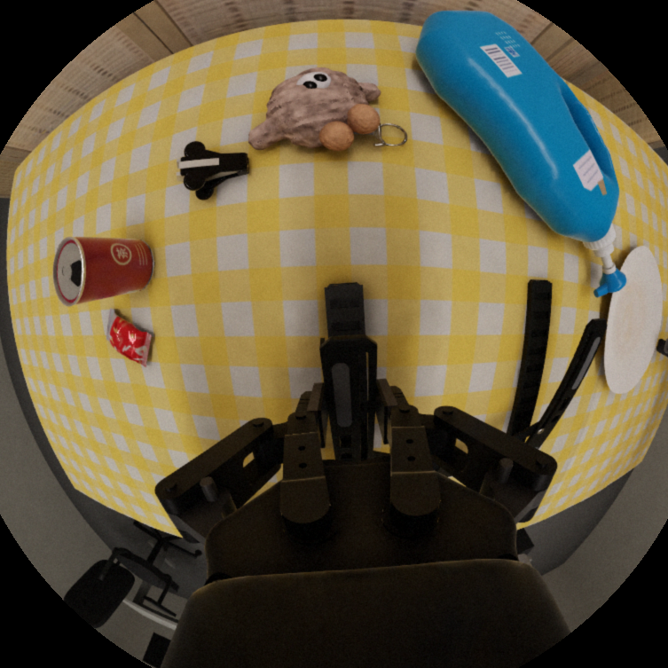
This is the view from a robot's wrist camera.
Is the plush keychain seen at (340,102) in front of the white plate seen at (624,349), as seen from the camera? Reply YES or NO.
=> YES.
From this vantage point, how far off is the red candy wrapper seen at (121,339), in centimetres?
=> I'd estimate 19.5 centimetres.
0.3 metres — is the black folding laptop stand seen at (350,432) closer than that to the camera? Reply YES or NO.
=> YES.
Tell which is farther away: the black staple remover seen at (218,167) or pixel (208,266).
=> My answer is pixel (208,266).
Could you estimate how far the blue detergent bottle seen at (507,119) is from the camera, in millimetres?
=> The depth is 111 millimetres.
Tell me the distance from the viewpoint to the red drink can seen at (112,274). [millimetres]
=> About 143 millimetres from the camera.
